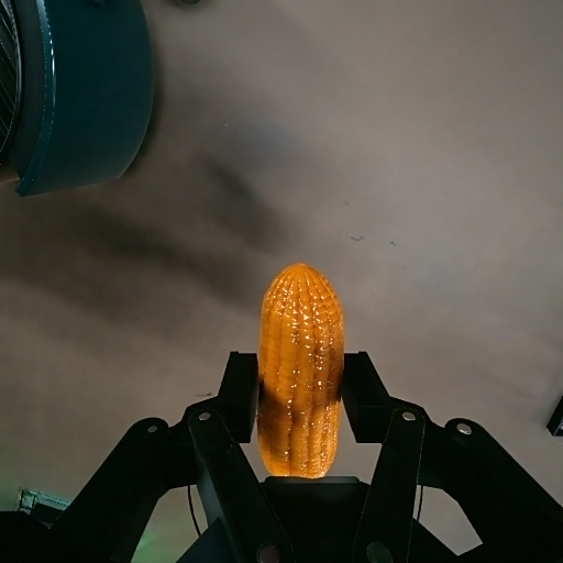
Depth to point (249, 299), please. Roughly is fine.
About 0.34 m

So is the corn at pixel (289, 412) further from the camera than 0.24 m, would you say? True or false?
False

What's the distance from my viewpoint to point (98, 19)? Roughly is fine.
About 0.16 m

